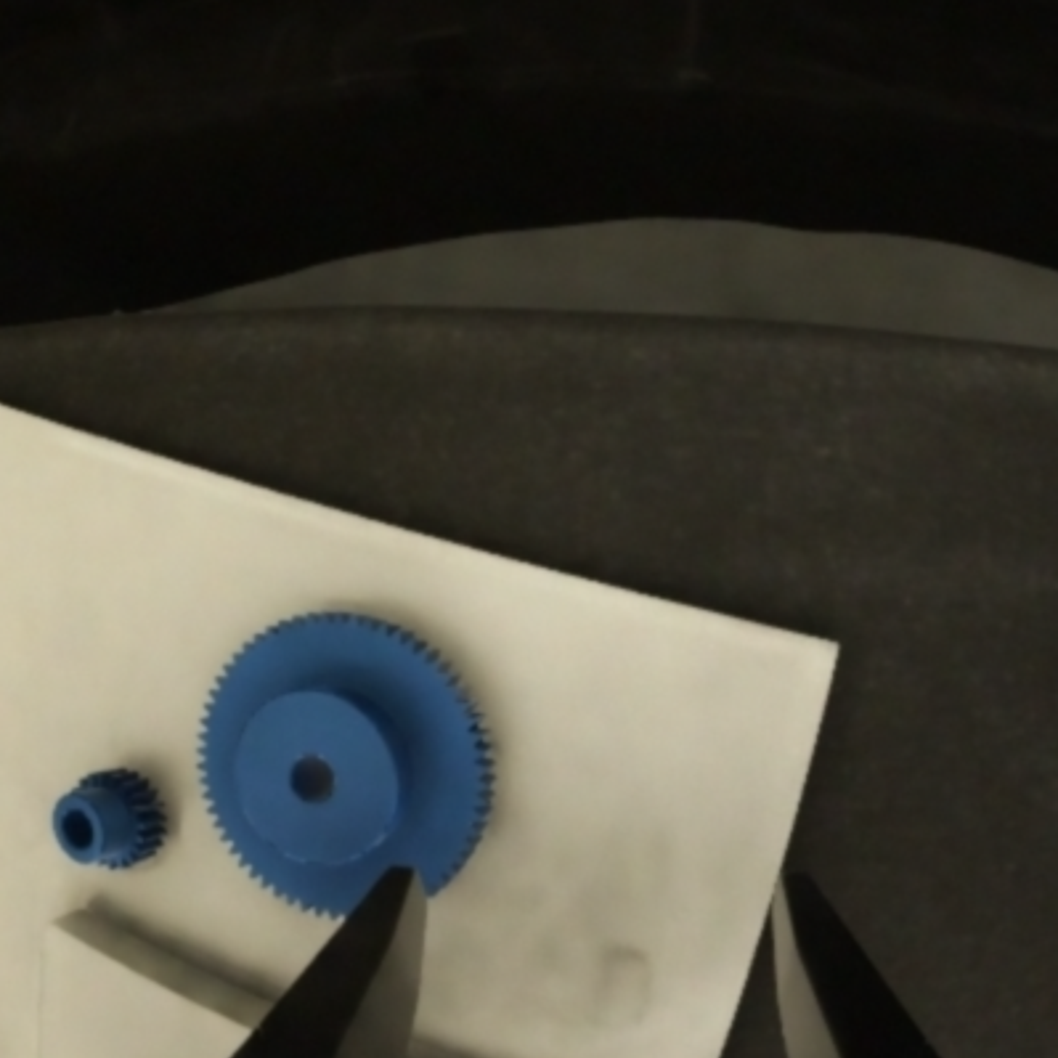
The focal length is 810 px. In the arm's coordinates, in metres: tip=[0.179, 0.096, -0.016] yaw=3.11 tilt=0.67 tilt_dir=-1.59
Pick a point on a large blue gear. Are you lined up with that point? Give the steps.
Large blue gear: pixel (372, 780)
Where the gripper would land, going straight down: (608, 831)
Offset right in the picture ≈ -0.041 m
Offset up in the picture ≈ 0.012 m
Picture right, in the arm's axes = (cos(yaw), sin(yaw)) = (cos(3.11), sin(3.11)) = (-1.000, 0.032)
Picture up, in the arm's axes = (-sin(yaw), cos(yaw)) = (-0.032, -1.000)
Move = offset right × picture right + offset up × picture up = -0.041 × (-1.000, 0.032) + 0.012 × (-0.032, -1.000) = (0.041, -0.013) m
Target = tip + move = (0.179, 0.096) + (0.041, -0.013) = (0.220, 0.083) m
Distance to move = √(0.041² + (-0.013)²) = 0.043 m
Lined up (within 0.02 m)? 0.043 ≥ 0.02, so no
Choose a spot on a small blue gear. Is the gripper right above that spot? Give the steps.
Small blue gear: pixel (115, 807)
Where the gripper would land, going straight down: (608, 831)
Offset right in the picture ≈ -0.104 m
Offset up in the picture ≈ -0.002 m
Picture right, in the arm's axes = (cos(yaw), sin(yaw)) = (cos(3.11), sin(3.11)) = (-1.000, 0.032)
Picture up, in the arm's axes = (-sin(yaw), cos(yaw)) = (-0.032, -1.000)
Move = offset right × picture right + offset up × picture up = -0.104 × (-1.000, 0.032) + (-0.002) × (-0.032, -1.000) = (0.104, -0.001) m
Target = tip + move = (0.179, 0.096) + (0.104, -0.001) = (0.283, 0.095) m
Distance to move = √(0.104² + (-0.001)²) = 0.104 m
Lined up (within 0.02 m)? 0.104 ≥ 0.02, so no
